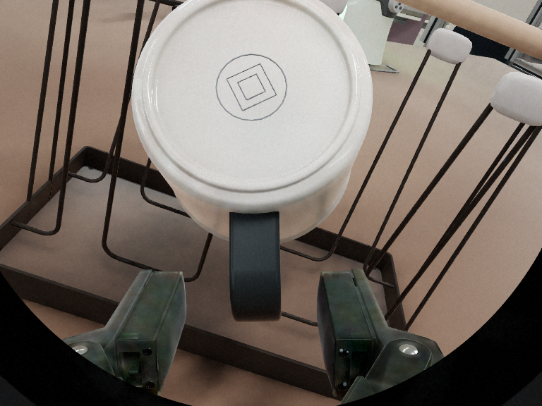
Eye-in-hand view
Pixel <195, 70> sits seventeen centimetres from the camera.
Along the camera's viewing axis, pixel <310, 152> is sixteen centimetres out.
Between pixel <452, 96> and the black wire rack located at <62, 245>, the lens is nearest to the black wire rack located at <62, 245>.
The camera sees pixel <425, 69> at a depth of one hundred ten centimetres.
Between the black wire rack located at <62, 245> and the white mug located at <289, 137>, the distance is seventeen centimetres.
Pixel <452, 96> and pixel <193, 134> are ninety centimetres apart.
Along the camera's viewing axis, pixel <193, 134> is seventeen centimetres out.
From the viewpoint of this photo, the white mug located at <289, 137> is seventeen centimetres away.
